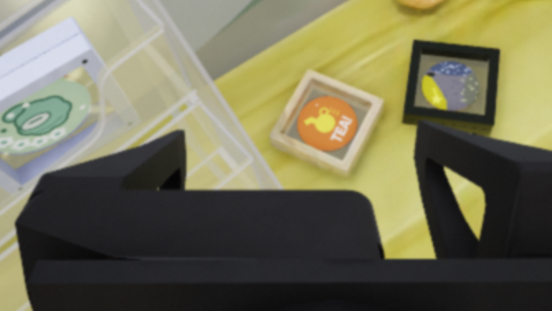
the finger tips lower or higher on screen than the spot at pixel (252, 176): higher
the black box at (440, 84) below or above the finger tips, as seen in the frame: above
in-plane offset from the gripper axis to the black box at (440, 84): 0.126 metres to the right, 0.111 metres down
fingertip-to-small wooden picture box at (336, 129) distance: 0.299 metres
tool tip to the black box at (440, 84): 0.329 metres
